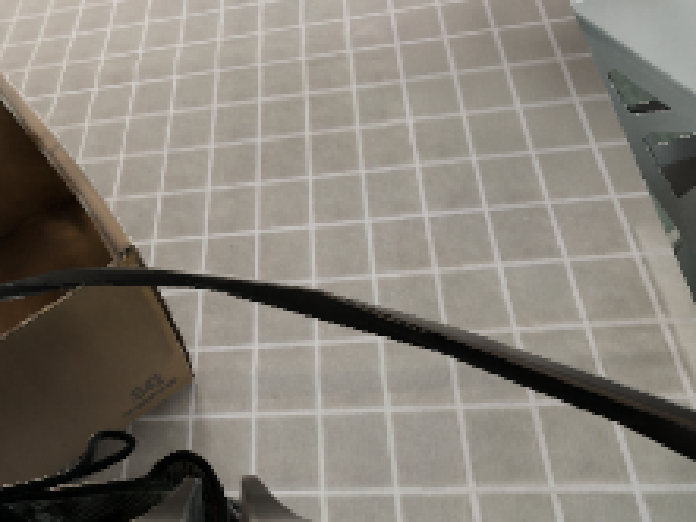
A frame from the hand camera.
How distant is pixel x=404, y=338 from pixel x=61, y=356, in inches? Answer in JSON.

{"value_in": 9.4}

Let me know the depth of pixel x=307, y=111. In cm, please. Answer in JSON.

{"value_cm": 49.9}

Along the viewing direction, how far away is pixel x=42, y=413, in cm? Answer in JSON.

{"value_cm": 26.6}

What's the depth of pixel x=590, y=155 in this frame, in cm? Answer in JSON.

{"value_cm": 45.4}

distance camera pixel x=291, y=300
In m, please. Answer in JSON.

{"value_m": 0.074}

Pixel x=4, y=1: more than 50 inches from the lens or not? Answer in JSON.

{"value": false}

